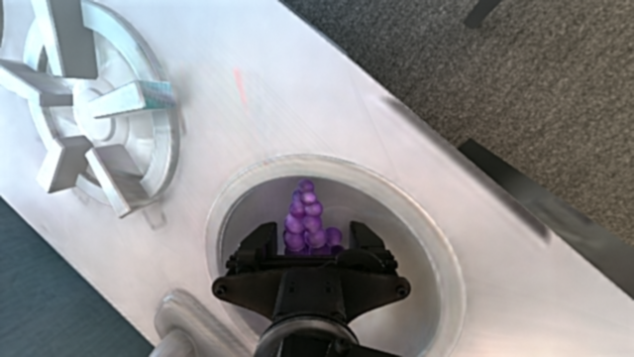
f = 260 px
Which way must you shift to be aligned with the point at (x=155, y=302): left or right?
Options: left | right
left
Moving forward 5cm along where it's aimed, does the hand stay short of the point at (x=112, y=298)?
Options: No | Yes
No
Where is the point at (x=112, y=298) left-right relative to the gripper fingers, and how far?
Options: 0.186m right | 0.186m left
0.186m left
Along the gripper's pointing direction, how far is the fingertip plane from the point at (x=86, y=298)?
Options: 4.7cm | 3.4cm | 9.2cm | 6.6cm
4.7cm
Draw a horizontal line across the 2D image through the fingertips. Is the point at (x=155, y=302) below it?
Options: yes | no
yes
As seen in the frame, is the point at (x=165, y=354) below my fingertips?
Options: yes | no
yes
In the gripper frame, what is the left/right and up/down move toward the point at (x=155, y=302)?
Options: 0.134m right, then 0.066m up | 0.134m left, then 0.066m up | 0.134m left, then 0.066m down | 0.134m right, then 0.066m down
0.134m left, then 0.066m down
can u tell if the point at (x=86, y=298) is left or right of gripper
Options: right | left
left
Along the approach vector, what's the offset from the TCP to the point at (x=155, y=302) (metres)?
0.010m.
